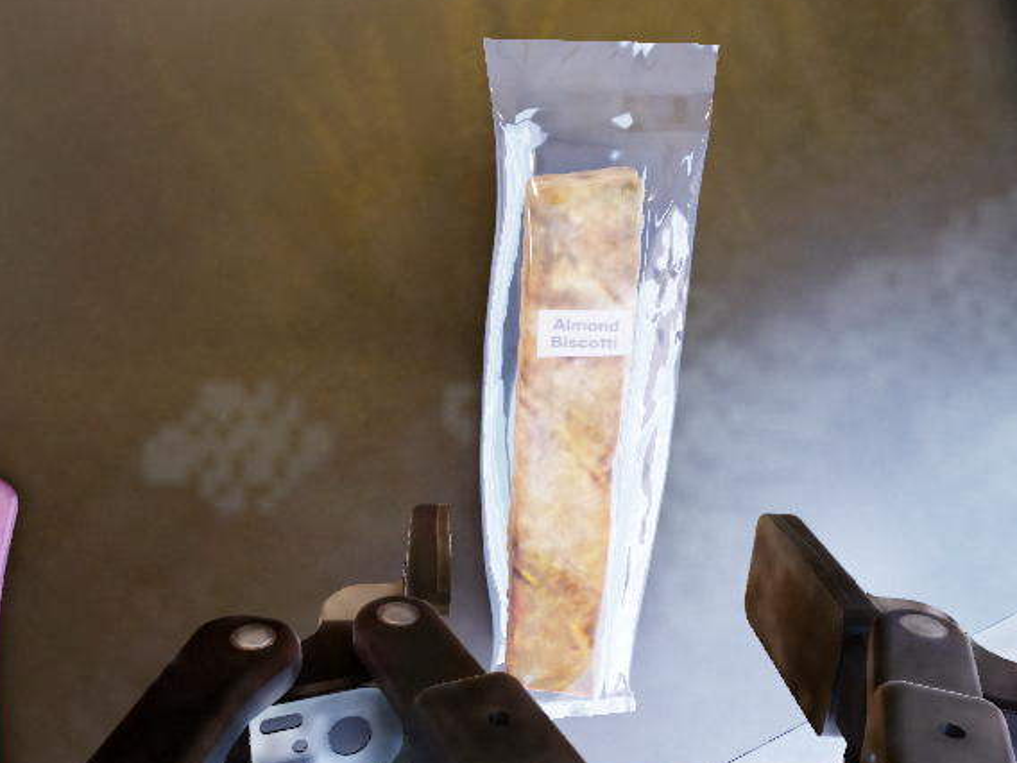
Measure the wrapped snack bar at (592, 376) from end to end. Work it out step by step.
Actual span ≈ 15.6 cm
Edge pixels: (584, 716), (601, 41)
Apparent span = √((601 - 584)² + (716 - 41)²) = 675 px
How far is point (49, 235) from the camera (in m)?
0.208
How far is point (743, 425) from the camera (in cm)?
22.2
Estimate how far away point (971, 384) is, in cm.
21.8
